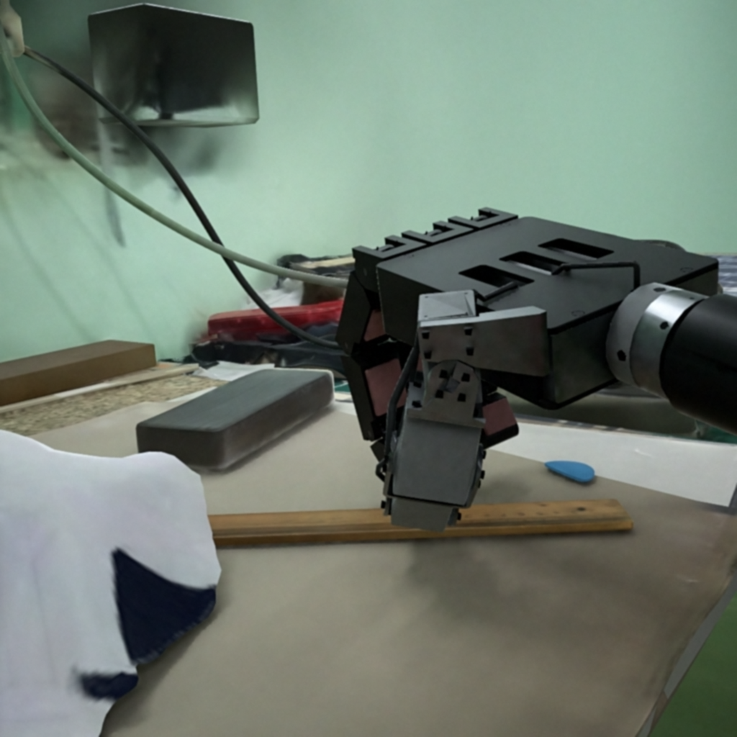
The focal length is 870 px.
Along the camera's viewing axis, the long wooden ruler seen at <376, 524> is 48.9 centimeters out.
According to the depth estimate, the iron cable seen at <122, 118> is 82.8 centimeters from the camera.
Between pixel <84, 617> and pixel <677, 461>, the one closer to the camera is pixel <84, 617>.
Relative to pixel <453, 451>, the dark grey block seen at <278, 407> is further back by 30.1 centimeters.
